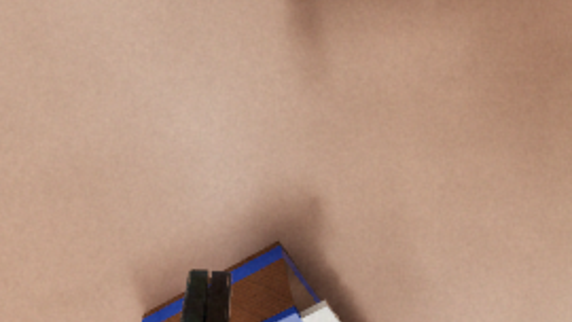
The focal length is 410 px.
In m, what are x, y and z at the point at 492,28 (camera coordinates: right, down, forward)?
(0.163, -0.104, 0.365)

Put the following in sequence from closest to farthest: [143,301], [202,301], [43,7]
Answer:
[202,301]
[43,7]
[143,301]

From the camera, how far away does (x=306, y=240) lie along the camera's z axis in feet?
1.382

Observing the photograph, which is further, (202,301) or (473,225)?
(473,225)

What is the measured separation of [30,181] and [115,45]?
5.91 inches

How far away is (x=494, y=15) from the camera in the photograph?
36.2 centimetres

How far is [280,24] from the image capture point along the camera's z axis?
0.335 metres

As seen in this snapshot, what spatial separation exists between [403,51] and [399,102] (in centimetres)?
4.3

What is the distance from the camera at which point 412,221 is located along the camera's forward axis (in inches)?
16.98

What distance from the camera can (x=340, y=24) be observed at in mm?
343

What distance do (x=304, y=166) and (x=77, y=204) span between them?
0.218m

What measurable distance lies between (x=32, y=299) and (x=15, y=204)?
4.68 inches

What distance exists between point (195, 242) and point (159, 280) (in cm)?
6.3

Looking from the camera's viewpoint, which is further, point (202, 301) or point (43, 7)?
point (43, 7)

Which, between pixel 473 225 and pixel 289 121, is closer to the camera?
pixel 289 121

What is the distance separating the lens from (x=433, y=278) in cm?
46.8

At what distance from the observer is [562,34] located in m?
0.378

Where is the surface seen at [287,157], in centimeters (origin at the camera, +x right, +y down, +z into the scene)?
(-0.2, -0.1, 38.1)

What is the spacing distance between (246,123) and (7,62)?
19.9 centimetres

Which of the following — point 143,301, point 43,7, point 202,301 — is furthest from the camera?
point 143,301

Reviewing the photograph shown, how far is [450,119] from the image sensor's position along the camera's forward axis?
0.392 metres

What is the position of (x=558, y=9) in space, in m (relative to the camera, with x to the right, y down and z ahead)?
(0.212, -0.117, 0.368)

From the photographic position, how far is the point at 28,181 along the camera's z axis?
348mm
